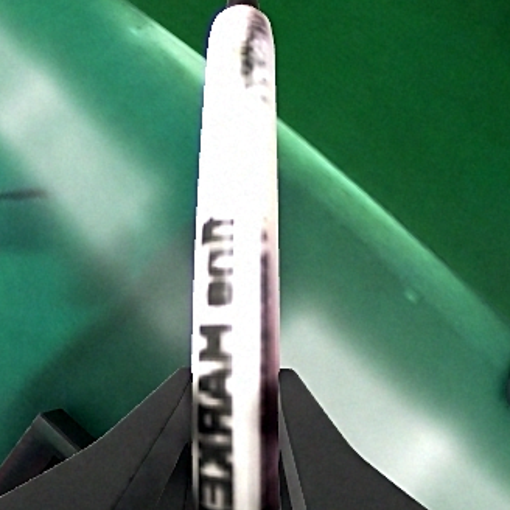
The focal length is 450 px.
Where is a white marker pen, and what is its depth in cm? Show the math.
Position in the image: (235, 140)
Opposite edges: (194, 279), (277, 279)
Size in pixels = 277 - 194 = 83 px
Actual size ≈ 1.5 cm
Distance = focal length · actual size / size in pixels = 450 · 1.5 / 83 = 8.1 cm
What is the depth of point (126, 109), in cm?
19.0
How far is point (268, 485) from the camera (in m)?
0.066
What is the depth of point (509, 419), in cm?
14.9
